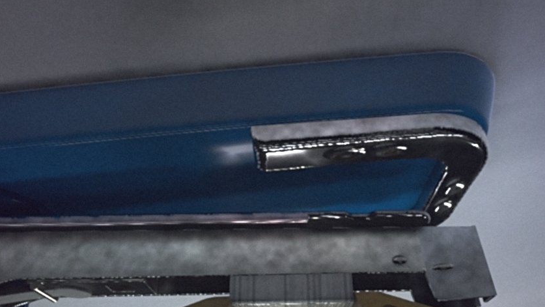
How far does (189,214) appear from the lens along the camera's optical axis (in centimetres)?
9.3

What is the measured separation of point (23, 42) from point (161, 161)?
31 mm

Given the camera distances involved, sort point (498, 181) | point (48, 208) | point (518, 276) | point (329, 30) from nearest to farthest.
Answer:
point (329, 30) < point (48, 208) < point (498, 181) < point (518, 276)

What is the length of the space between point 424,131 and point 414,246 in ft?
0.079

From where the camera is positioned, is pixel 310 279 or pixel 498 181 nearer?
pixel 310 279

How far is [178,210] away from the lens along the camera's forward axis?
113 mm

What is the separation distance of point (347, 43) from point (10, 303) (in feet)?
0.293

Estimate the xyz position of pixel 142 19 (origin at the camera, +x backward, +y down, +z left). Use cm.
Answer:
(-8.0, -2.2, 2.2)

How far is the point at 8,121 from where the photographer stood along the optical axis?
0.089 metres

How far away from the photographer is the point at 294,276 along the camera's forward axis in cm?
9.1

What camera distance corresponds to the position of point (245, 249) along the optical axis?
0.309 ft

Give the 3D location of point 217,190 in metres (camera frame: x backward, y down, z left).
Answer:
(-0.105, 0.008, 0.012)

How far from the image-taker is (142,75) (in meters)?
0.091

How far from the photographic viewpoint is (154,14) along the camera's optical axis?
7.9 cm

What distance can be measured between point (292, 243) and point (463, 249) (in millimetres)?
34

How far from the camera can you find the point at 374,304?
0.272 ft

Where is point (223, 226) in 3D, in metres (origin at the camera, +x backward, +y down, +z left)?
(-0.096, 0.015, 0.010)

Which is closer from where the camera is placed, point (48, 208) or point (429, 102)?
point (429, 102)

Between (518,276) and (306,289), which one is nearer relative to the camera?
(306,289)

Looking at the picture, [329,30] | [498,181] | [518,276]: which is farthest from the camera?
[518,276]

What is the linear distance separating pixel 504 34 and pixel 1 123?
95mm

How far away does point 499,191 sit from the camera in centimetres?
14.6

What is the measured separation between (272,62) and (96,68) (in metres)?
0.032
